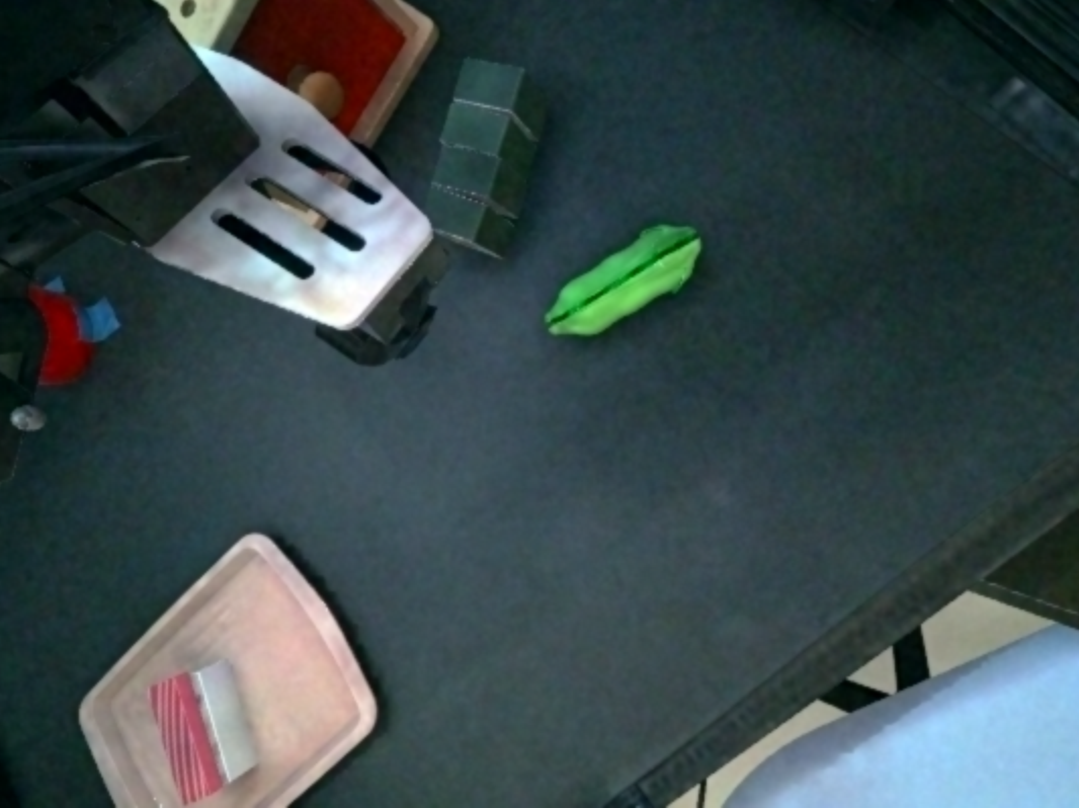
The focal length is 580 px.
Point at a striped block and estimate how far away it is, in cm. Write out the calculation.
Pixel: (164, 699)
Edges: (167, 680), (203, 797)
Size in pixels = sqrt((203 - 167)**2 + (797 - 680)**2) = 122 px
True size ~ 7.3 cm
Distance = focal length * true size / size in pixels = 580 * 7.3 / 122 = 34.7 cm
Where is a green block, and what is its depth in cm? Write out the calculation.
Pixel: (490, 177)
Edges: (439, 160), (524, 196)
Size in pixels = sqrt((524 - 439)**2 + (196 - 160)**2) = 92 px
True size ~ 4.9 cm
Distance = focal length * true size / size in pixels = 580 * 4.9 / 92 = 30.9 cm
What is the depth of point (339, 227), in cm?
18.2
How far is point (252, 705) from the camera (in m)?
0.39
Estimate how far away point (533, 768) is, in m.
0.34
